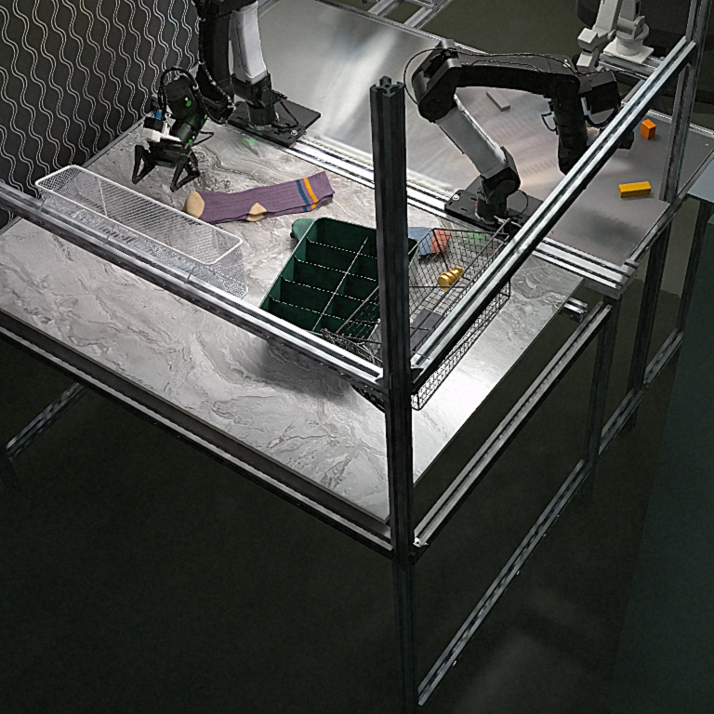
Prompt: Tell me the distance between the camera and the spot at [331, 206]. Give it in m. Just the number.
Response: 2.72

Prompt: Quick one: the large black wire basket @ [500, 221] or the purple sock @ [267, 199], which is farther out from the camera?
Response: purple sock

Prompt: Measure the white mesh basket @ [228, 277] to the purple sock @ [267, 199], straight line. Give it in m. Just the number.
Response: 0.72

Prompt: How far into the scene is the spot at [380, 133], counting from the camera? Give it in m. Just the number.
Response: 1.49

Prompt: which of the spot at [606, 185] and the white mesh basket @ [228, 277] does the camera see from farther away
Response: spot at [606, 185]

Prompt: How far away does the spot at [431, 358] sit from the point where this was shot? Give it in m. Just the number.
Response: 1.87

Prompt: From where this photo was taken, how far away is the spot at [412, 531]? Give it in m. Just the number.
Response: 2.12

